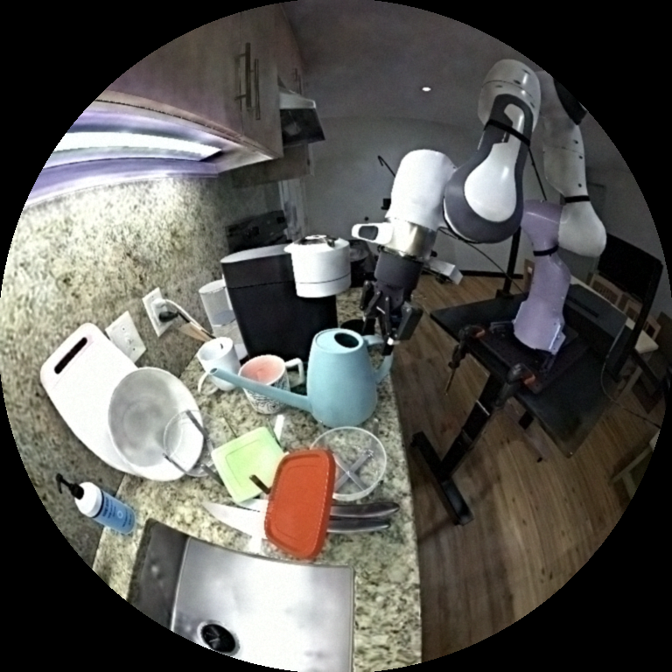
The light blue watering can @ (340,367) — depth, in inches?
Around 14.4 inches.

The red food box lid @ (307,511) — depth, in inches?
Around 8.8 inches.

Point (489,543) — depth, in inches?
Around 25.2 inches.

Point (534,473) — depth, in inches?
Around 34.3 inches.

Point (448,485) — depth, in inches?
Around 36.0 inches.

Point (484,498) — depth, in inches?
Around 34.0 inches.

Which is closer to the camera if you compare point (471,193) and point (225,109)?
Point (471,193).

